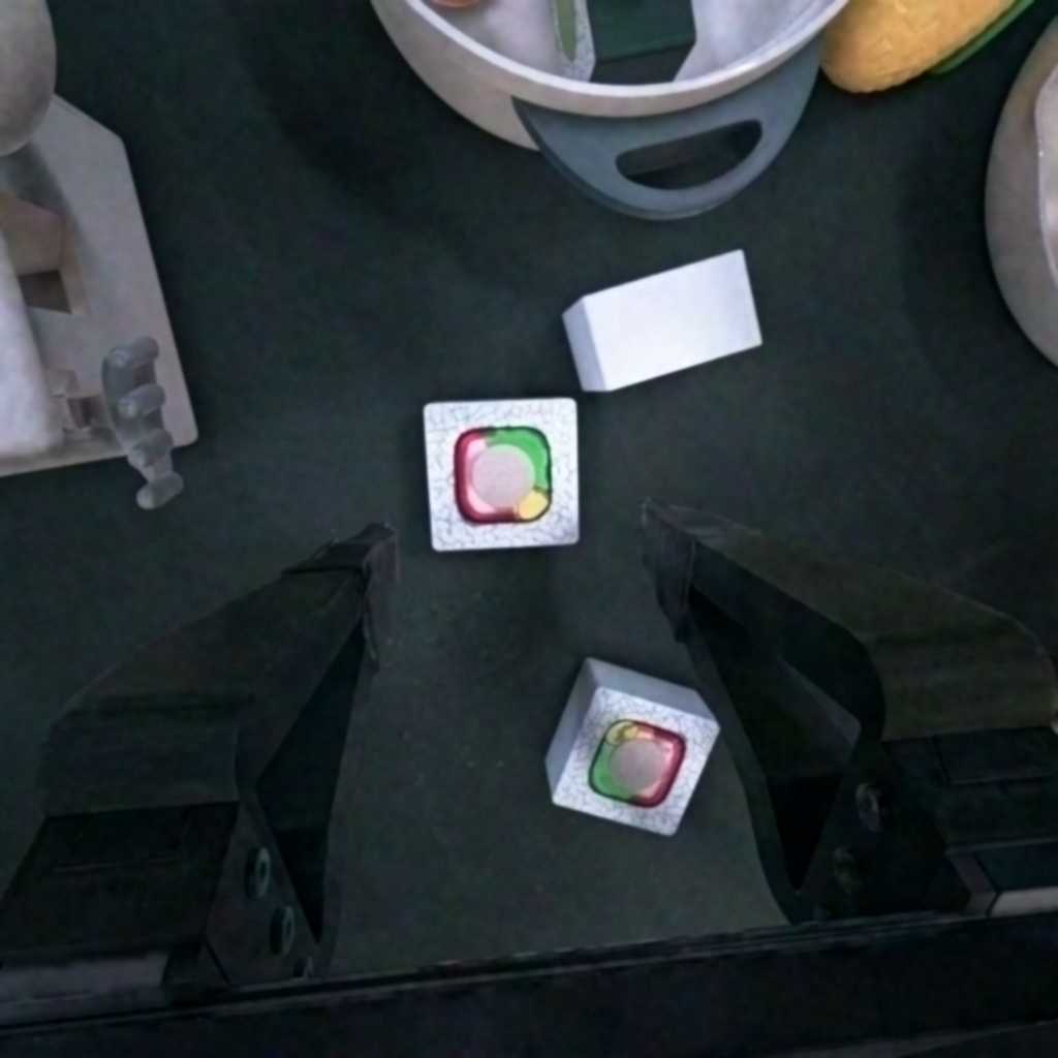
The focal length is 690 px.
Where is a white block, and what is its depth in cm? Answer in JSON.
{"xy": [499, 484], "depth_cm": 16.9}
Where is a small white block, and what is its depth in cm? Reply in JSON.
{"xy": [714, 304], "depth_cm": 15.1}
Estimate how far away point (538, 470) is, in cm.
17.0
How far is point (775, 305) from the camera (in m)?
0.19
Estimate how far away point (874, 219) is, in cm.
18.6
